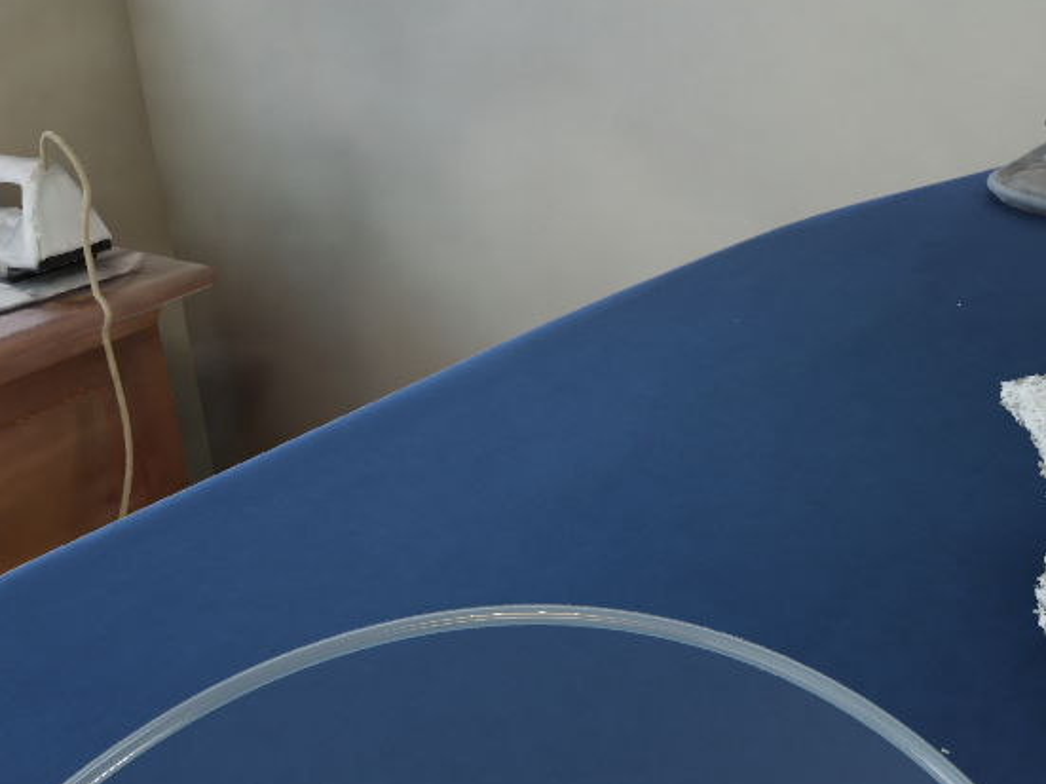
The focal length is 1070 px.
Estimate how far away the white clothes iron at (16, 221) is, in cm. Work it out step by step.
Physical size ≈ 14.1 cm
Edges: (8, 284), (26, 157)
Apparent size = sqrt((26 - 8)^2 + (284 - 157)^2) = 128 px
Distance = focal length * physical size / apparent size = 1070 * 14.1 / 128 = 117.9 cm
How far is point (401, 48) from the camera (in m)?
1.25
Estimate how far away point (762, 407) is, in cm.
33.3
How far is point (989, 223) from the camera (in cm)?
49.6
